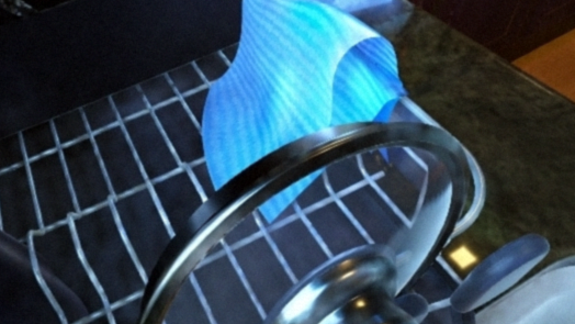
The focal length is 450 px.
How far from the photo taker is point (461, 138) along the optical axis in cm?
43.9

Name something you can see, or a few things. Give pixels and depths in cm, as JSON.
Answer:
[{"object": "glass pot lid", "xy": [214, 313], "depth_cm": 14.0}]

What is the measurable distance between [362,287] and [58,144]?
1.093ft

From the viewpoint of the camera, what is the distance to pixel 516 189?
400 mm

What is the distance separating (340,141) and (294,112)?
0.182 metres

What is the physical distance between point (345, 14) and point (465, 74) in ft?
0.842

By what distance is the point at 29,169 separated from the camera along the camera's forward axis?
1.208 ft

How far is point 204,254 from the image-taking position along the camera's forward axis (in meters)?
0.128

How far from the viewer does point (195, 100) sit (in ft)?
1.535

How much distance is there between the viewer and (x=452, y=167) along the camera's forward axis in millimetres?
180

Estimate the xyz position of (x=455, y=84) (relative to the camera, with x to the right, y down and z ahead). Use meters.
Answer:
(0.171, -0.079, 0.488)

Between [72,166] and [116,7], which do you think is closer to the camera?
[116,7]

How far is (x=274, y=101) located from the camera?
33.3 centimetres

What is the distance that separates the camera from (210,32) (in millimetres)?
441

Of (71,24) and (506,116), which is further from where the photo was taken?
(506,116)

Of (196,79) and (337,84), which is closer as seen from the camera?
(337,84)

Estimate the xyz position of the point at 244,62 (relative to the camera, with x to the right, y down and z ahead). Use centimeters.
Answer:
(-3.8, -8.5, 38.2)

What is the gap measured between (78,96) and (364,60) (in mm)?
271
